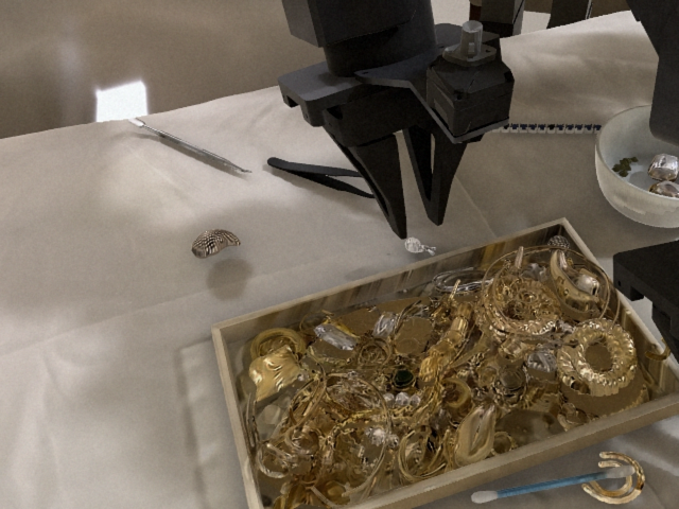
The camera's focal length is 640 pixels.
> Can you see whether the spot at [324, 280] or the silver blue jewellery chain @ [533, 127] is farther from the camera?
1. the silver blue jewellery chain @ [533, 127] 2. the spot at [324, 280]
1
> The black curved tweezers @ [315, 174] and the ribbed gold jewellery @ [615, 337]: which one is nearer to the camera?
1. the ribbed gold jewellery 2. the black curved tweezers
1
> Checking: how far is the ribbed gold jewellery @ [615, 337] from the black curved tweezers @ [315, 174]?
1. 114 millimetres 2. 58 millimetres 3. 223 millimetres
3
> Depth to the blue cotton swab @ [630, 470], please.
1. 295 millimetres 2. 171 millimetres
1
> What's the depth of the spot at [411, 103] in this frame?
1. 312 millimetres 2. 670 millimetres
1
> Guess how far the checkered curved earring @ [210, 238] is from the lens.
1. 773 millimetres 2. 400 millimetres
2
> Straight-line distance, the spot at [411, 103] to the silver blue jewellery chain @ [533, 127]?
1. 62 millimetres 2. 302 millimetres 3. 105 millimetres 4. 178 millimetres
4
